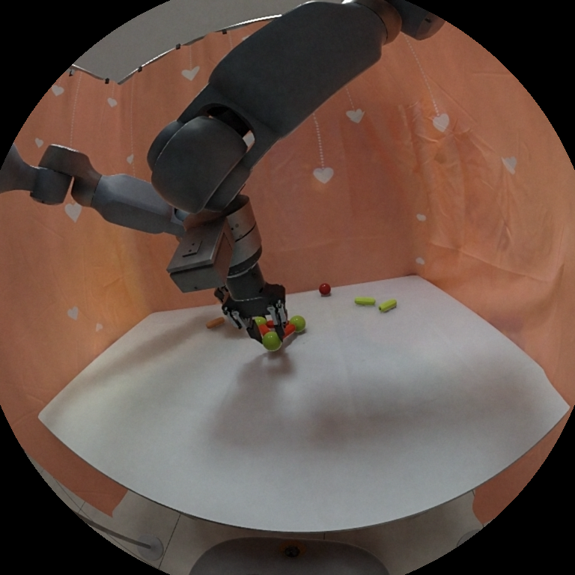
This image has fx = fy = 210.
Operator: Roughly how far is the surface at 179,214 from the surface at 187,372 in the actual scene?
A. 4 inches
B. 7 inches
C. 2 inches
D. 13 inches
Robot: D.
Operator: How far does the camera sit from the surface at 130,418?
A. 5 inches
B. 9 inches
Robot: B.
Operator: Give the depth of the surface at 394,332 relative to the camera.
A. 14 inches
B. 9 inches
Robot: A.
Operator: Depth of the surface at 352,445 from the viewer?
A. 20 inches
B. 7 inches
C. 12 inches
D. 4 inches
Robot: B.
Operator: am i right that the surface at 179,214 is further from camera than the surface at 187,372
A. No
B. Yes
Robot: B.
